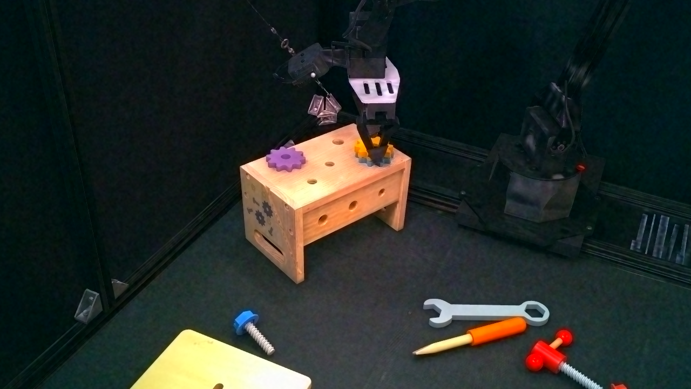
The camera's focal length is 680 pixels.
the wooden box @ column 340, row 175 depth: 92.2 cm
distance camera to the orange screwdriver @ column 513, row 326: 85.7 cm
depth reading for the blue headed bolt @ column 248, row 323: 83.7 cm
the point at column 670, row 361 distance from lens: 84.4 cm
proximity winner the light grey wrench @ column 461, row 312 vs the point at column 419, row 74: the light grey wrench @ column 461, row 312
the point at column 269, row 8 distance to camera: 105.0 cm
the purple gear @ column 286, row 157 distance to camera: 94.9 cm
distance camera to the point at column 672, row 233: 106.1 cm
